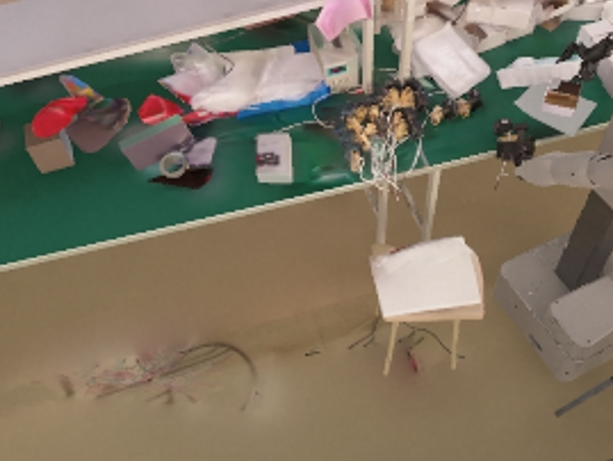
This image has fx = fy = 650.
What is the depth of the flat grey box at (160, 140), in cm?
231.4
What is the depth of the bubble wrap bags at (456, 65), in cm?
245.4
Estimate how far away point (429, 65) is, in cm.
246.1
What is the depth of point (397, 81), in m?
2.470
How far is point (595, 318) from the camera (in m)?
2.352
